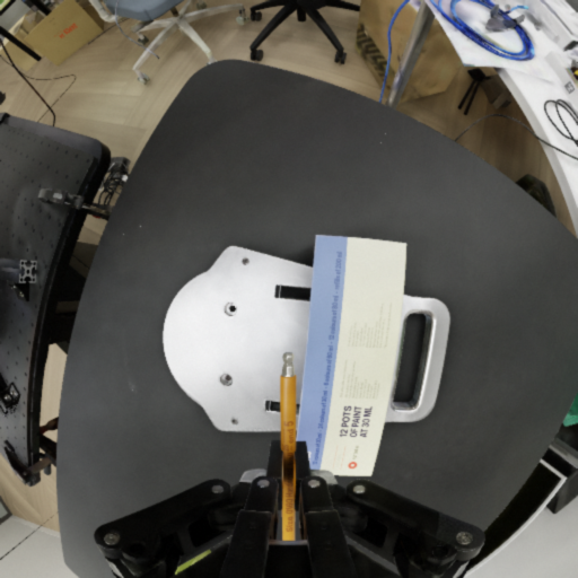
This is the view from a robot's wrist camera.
Prompt: What depth does the camera see the grey chair near column 146, row 19 at?
Response: 0.633 metres

Prompt: Can you tell how far the black chair near column 271, row 25 is from the camera?
Response: 0.865 metres

Prompt: How far is the point at column 448, row 436 to the grey chair near column 146, row 19?
Response: 1.467 metres

Prompt: Depth estimate for the point at column 82, row 385, please.
Response: 0.303 metres

Prompt: Distance between the black chair near column 271, row 25 and the point at column 491, row 335 please
Response: 1.395 metres

Prompt: what's the real distance the point at column 222, row 49 to the point at column 405, row 572
Response: 1.704 metres

